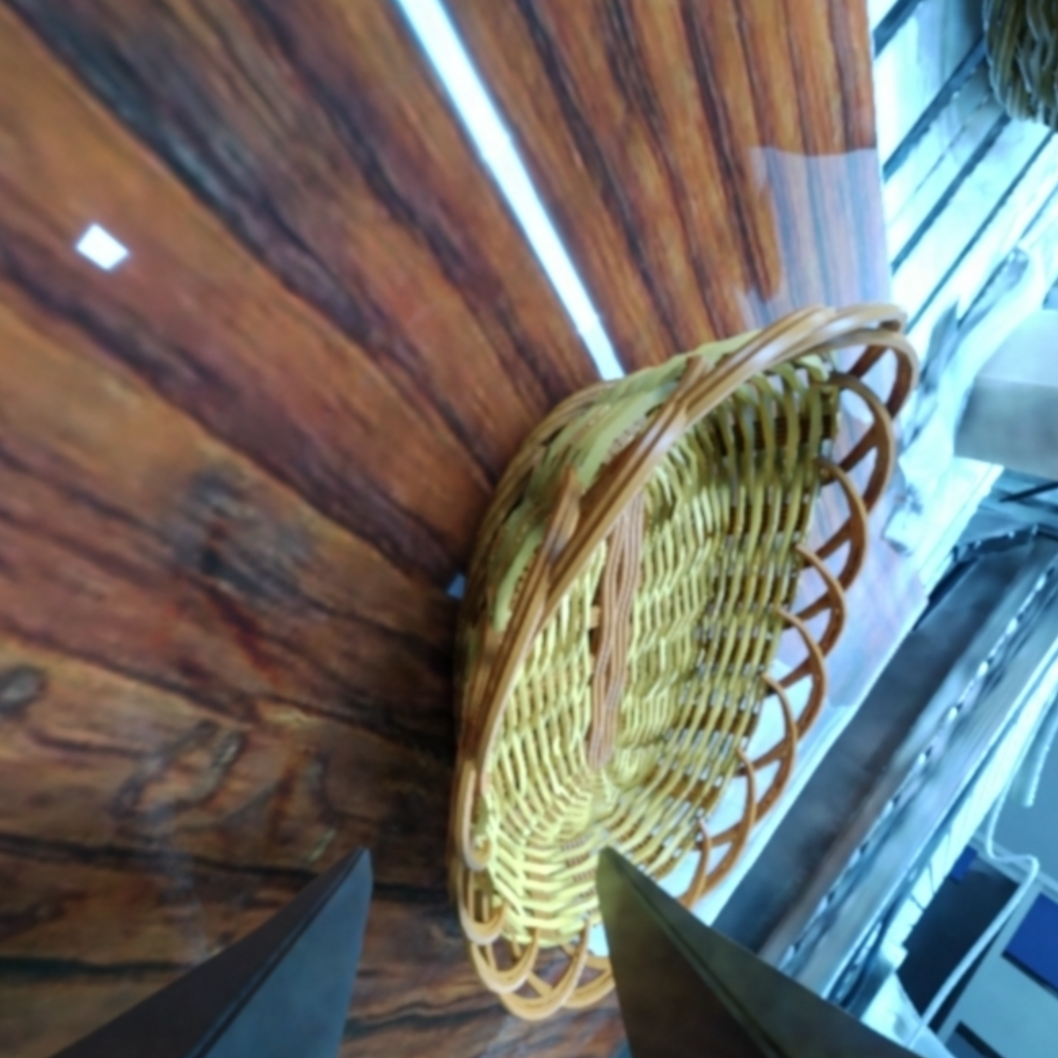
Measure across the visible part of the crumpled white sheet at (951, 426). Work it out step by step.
Actual size ≈ 16.5 cm
Edge pixels: (908, 556), (1004, 271)
Size in pixels = √((1004 - 908)² + (556 - 271)²) = 301 px
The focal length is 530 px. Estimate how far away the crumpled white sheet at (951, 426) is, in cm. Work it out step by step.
Distance = focal length · actual size / size in pixels = 530 · 16.5 / 301 = 29.1 cm
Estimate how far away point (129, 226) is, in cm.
7.4
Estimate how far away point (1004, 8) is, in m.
0.167
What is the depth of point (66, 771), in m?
0.095
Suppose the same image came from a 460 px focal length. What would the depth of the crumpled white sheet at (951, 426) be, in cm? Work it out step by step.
Distance = focal length · actual size / size in pixels = 460 · 16.5 / 301 = 25.2 cm
